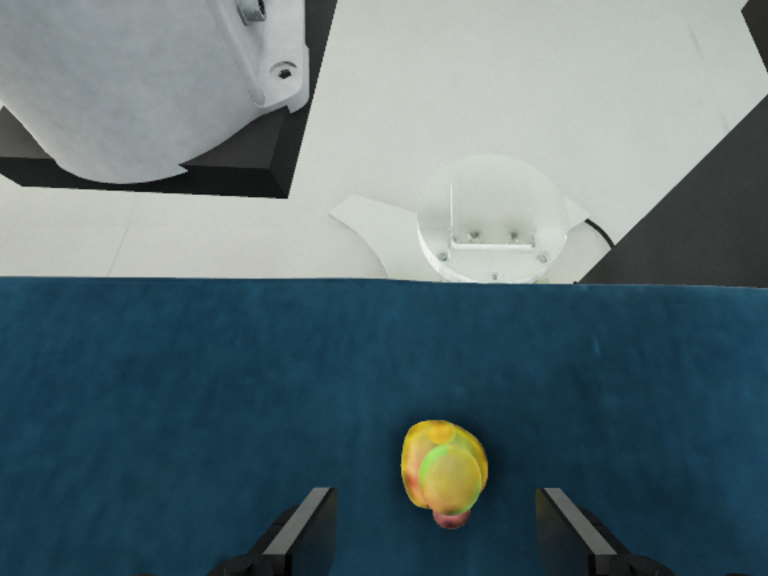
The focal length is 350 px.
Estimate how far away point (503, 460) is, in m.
0.160
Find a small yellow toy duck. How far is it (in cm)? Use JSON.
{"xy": [442, 480], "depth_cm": 12.2}
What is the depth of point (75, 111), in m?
0.161
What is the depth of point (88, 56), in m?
0.147
